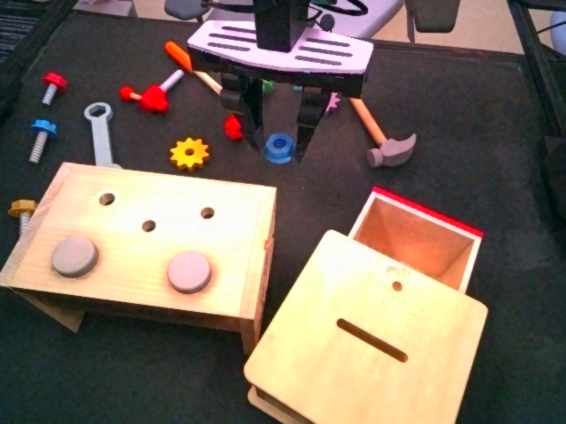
camera to the wooden drawer box at (354, 330) distance pls
Answer:
38.9 cm
Report the depth value at the red toy vice screw at (149, 104).
Answer:
57.3 cm
From the camera, how far is point (521, 207)?
Answer:
51.2 cm
Please report the distance between the lens and the round disc at (179, 274).
Answer:
30.3 cm
distance camera the blue flanged nut at (272, 140)
Answer:
40.1 cm
